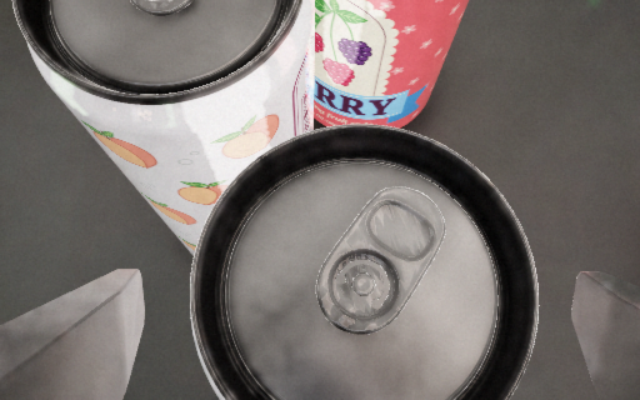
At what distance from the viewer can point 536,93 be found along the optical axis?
27.7 centimetres

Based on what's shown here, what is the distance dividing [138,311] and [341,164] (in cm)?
4.6

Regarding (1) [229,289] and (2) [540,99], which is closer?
(1) [229,289]

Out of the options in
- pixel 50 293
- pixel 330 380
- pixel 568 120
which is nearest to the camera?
pixel 330 380

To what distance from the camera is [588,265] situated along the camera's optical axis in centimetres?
25.1

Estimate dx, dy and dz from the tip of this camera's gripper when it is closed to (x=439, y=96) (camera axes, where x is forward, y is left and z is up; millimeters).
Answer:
(166, -50, 68)

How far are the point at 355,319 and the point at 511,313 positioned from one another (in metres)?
0.025

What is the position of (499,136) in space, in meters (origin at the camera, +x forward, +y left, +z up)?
(0.270, -0.083, 0.029)

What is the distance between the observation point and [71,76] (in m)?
0.100

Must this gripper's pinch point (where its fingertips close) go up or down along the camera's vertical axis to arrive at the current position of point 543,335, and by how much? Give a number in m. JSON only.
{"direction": "down", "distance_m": 0.037}

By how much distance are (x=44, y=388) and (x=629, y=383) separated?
0.086 metres

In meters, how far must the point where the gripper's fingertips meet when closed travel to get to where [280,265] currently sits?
0.022

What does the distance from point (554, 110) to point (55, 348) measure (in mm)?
254

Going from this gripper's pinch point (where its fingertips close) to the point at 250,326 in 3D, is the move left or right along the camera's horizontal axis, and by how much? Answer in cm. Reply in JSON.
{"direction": "left", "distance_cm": 1.8}

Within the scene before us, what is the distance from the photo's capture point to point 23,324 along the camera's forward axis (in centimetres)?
8.0

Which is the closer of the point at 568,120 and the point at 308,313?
the point at 308,313

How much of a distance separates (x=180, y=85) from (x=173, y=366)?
16.1 cm

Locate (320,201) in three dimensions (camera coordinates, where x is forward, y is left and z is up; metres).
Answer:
(0.098, 0.000, 0.000)

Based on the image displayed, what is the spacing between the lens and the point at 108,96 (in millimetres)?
100

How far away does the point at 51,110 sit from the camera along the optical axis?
0.270 metres

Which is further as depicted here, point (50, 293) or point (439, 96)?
point (439, 96)

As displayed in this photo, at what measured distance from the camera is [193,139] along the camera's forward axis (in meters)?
0.111

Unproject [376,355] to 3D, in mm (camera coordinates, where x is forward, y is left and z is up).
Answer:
(90, -9, -24)

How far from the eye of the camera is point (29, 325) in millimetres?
80

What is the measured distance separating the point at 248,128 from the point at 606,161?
0.210 m

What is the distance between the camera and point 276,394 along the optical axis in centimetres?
8.8

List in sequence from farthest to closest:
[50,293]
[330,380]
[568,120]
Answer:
[568,120] > [50,293] > [330,380]
